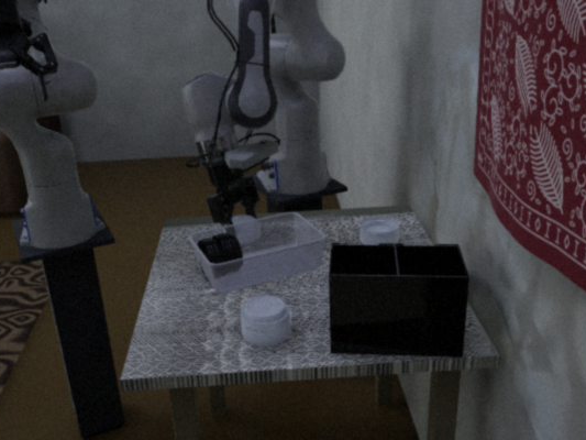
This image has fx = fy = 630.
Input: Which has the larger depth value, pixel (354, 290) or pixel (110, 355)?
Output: Pixel (110, 355) is the farther one.
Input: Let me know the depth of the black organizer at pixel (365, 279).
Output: Close to 0.95 metres.
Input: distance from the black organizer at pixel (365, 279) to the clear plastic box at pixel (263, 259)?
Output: Straight line: 0.30 metres.
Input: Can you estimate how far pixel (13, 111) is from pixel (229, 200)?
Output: Just about 0.47 metres.
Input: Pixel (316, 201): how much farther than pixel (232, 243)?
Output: Pixel (316, 201) is 0.48 metres farther back.
